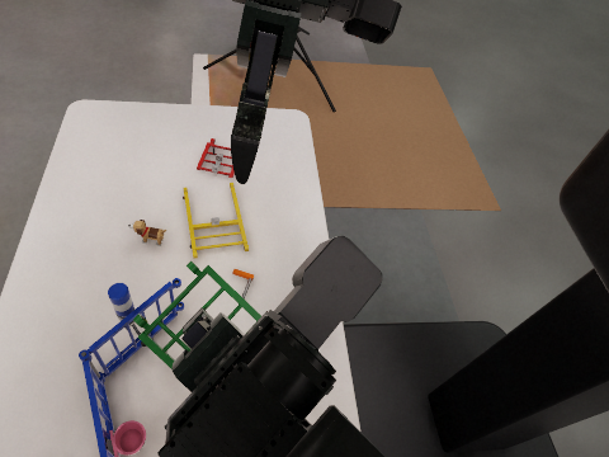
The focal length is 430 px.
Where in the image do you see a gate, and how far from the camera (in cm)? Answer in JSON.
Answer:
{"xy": [213, 222], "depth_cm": 85.8}

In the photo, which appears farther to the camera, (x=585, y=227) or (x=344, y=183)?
(x=344, y=183)

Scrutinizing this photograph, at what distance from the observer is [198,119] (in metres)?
1.060

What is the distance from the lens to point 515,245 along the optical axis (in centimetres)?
203.9

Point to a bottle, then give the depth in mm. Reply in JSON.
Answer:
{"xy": [123, 296], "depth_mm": 589}

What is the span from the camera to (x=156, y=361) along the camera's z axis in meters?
0.692

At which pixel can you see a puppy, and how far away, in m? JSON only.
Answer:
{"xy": [137, 227], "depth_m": 0.786}

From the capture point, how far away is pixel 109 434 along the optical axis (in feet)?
1.930

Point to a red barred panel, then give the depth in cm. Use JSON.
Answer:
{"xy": [215, 166], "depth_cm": 94.3}

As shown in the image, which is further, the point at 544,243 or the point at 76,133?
the point at 544,243

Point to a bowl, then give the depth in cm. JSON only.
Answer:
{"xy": [136, 433], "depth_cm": 59.7}

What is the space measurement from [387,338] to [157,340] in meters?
0.783

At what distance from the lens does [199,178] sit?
94.5cm

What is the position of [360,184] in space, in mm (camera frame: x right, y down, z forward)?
(268, -212, 2124)

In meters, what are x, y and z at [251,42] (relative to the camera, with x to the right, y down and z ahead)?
(-0.052, -0.180, 0.417)

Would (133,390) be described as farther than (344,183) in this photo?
No

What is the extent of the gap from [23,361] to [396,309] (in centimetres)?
135.5

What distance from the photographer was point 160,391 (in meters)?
0.665

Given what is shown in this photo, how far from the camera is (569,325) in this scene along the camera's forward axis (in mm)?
751

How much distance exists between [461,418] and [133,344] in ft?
2.608

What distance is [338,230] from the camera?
1.937 m

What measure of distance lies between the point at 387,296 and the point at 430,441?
26.67 inches
